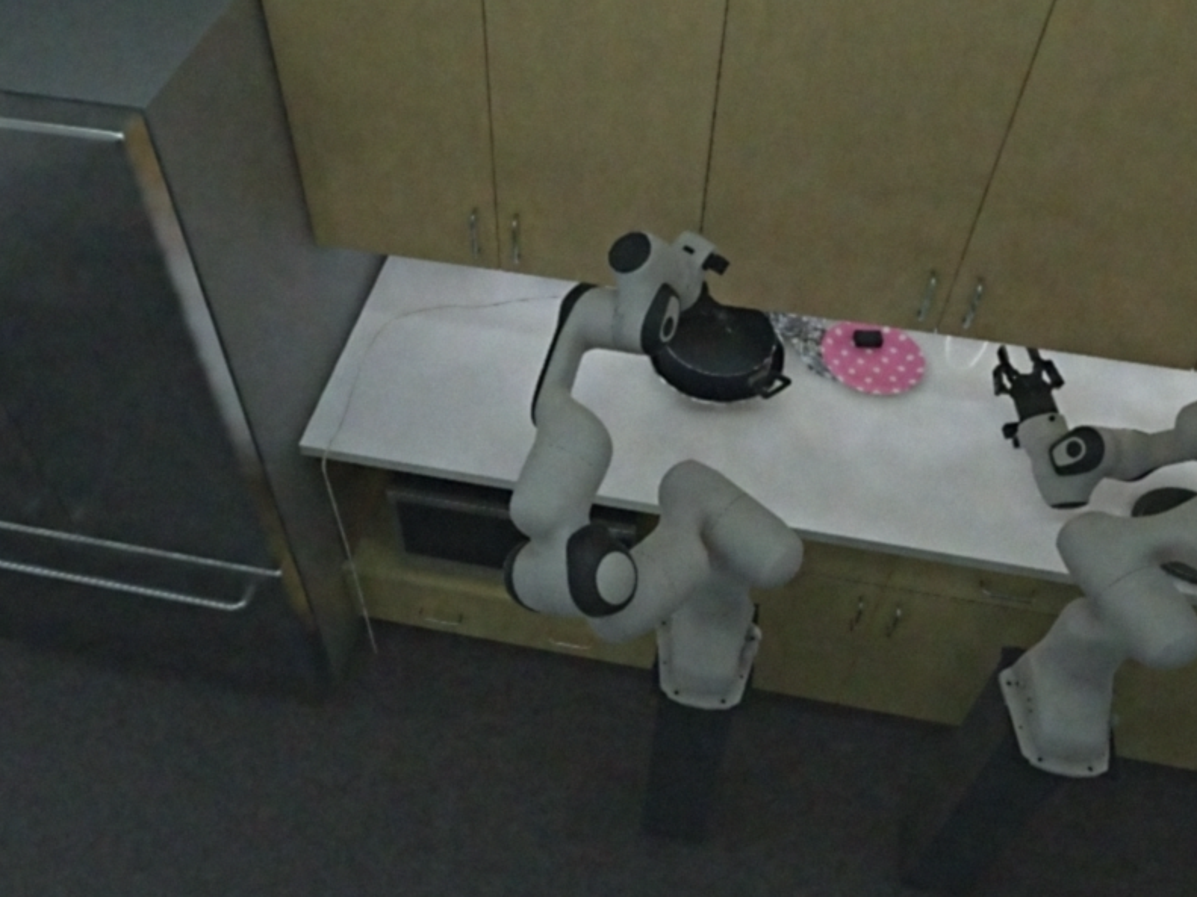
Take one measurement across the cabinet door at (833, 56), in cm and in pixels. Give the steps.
Actual size ≈ 45.0 cm
Endpoints: (723, 44), (1025, 78)
Size in the image = √((1025 − 723)² + (78 − 44)²) = 304 px
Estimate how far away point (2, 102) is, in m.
1.493
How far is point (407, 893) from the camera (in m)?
2.438
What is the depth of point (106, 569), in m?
2.377
